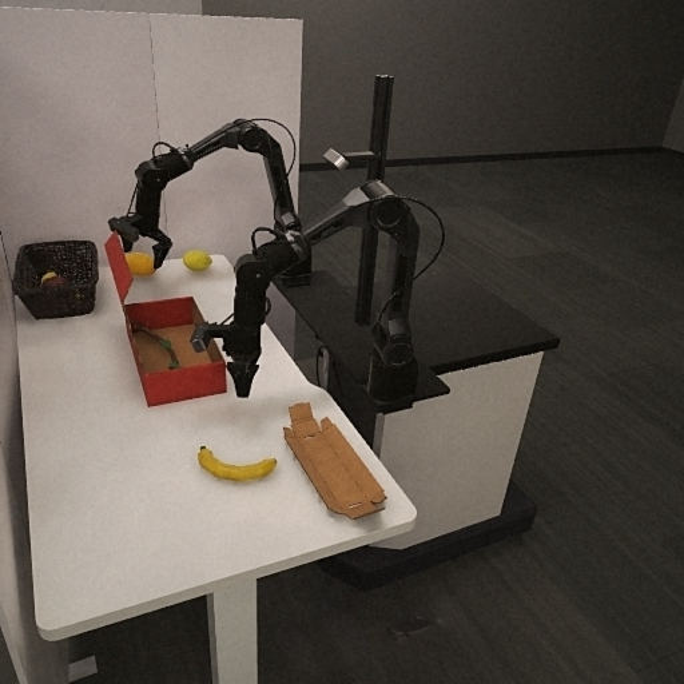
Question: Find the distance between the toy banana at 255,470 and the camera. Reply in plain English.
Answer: Around 1.08 metres.

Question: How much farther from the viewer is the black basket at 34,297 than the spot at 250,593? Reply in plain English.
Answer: The gap is 0.35 metres.

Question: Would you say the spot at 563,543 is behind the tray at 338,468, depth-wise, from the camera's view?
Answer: yes

